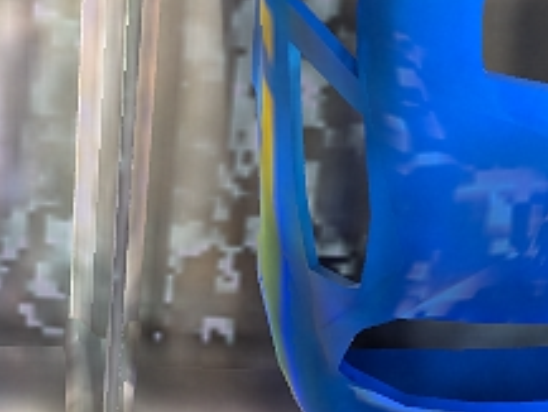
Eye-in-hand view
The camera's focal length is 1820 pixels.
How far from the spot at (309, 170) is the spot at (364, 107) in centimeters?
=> About 4.8 cm
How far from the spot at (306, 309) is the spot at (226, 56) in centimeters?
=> About 3.0 cm
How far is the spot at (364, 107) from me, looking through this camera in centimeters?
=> About 15.8 cm
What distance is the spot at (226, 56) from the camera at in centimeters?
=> About 19.7 cm
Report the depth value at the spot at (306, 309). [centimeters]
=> About 18.6 cm
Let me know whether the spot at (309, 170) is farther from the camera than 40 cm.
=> No
